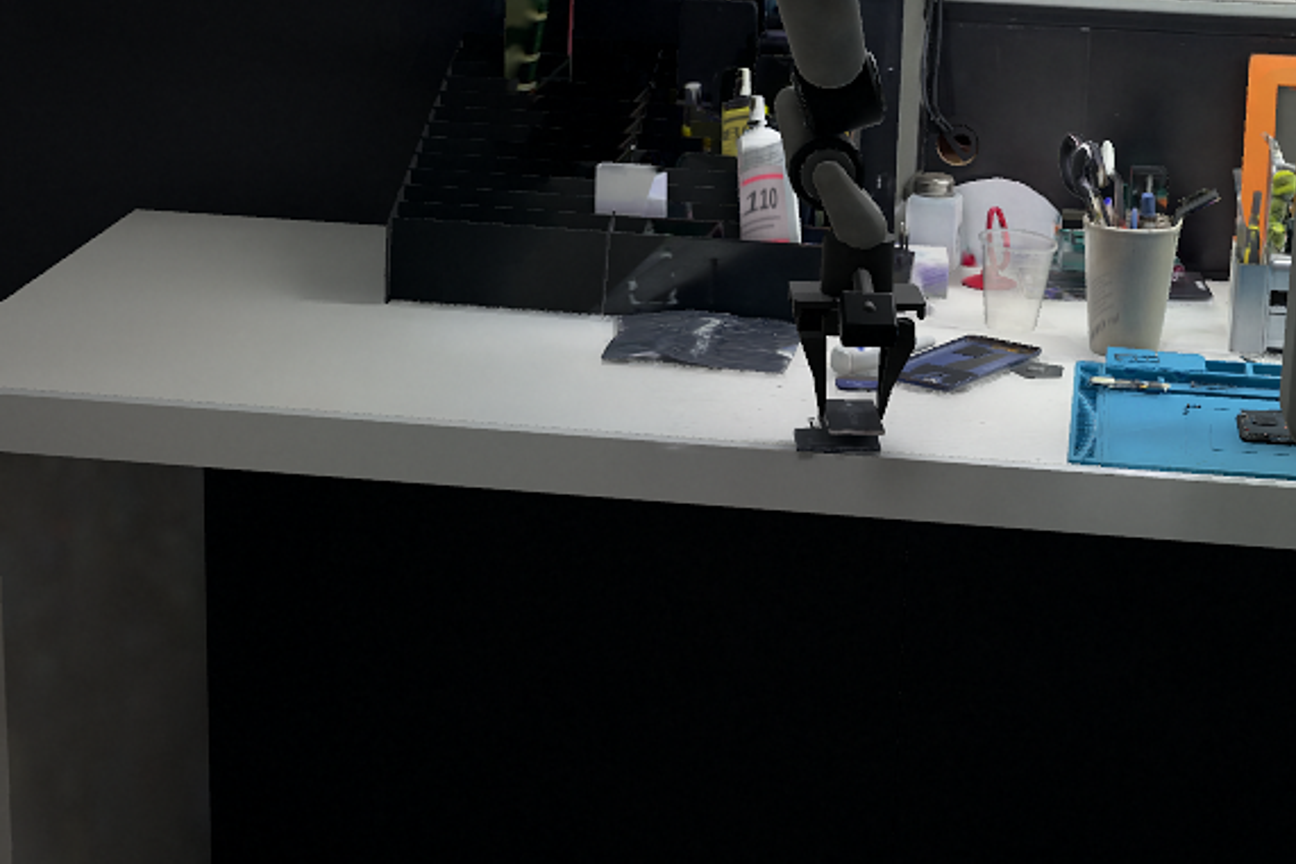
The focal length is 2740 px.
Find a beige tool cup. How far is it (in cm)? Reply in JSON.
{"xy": [1124, 259], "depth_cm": 238.0}
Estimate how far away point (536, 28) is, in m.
2.657
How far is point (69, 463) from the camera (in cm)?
257.2
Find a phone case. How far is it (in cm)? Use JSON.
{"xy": [529, 37], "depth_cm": 266.0}
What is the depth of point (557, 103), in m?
2.645
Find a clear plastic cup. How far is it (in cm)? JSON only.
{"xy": [1004, 300], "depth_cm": 247.5}
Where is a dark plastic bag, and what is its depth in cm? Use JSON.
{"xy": [670, 334], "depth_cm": 239.8}
